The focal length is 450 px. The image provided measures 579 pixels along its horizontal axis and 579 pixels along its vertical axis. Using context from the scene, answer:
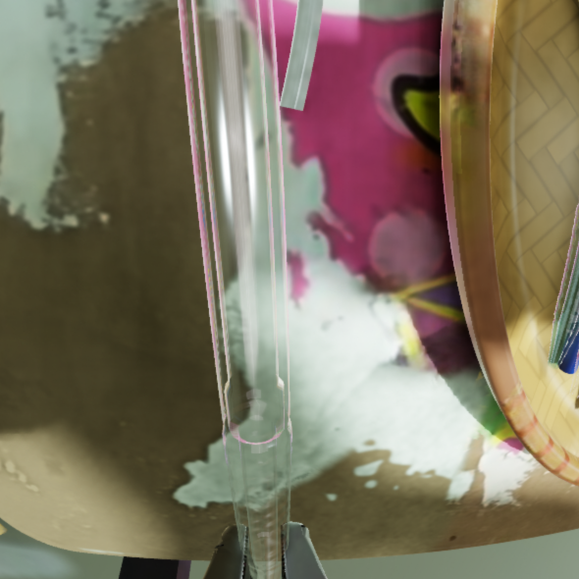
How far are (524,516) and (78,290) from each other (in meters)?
0.21

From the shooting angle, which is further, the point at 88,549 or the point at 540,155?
the point at 88,549

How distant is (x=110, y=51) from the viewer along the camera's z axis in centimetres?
9.0

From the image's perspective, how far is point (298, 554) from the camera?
0.237 feet

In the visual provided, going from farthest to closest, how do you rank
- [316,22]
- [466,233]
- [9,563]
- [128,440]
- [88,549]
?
[9,563] → [88,549] → [128,440] → [466,233] → [316,22]

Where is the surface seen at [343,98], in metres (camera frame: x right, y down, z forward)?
(0.013, -0.045, 0.099)

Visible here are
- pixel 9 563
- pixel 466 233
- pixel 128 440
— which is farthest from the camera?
pixel 9 563

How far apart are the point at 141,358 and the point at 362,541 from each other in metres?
0.13

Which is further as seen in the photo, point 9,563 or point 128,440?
point 9,563

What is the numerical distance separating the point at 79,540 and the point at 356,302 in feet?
0.56

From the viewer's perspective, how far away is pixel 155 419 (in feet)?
0.45

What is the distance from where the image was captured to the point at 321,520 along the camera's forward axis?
0.17 m

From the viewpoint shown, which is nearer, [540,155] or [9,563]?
[540,155]

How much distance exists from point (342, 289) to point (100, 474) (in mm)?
114

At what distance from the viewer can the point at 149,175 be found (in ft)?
0.34

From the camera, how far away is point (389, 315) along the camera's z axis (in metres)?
0.12

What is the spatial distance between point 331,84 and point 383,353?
0.08 meters

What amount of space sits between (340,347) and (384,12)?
0.09 metres

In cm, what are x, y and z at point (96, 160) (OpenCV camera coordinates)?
(-4.6, -3.3, 10.1)

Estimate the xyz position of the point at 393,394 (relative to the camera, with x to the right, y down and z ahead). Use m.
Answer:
(0.033, 0.033, 0.137)

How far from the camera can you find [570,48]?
0.291 ft

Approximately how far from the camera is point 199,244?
0.11 metres

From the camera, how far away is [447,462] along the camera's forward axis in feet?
0.50
